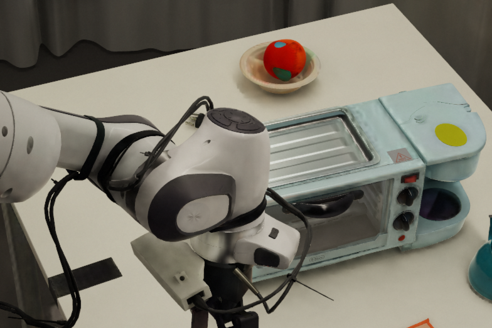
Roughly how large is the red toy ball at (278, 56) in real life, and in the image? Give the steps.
Actual span ≈ 8.1 cm
Edge pixels: (264, 52), (304, 65)
Span in pixels = √((304 - 264)² + (65 - 52)²) = 42 px
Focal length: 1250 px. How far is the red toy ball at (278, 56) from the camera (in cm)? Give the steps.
Depth = focal length · actual span / span in pixels = 1250 · 8.1 / 42 = 241.1 cm
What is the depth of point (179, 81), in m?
2.442
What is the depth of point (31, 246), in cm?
211.3
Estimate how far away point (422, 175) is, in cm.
199.3
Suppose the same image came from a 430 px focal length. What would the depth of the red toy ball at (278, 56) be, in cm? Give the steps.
Depth = focal length · actual span / span in pixels = 430 · 8.1 / 42 = 82.9 cm
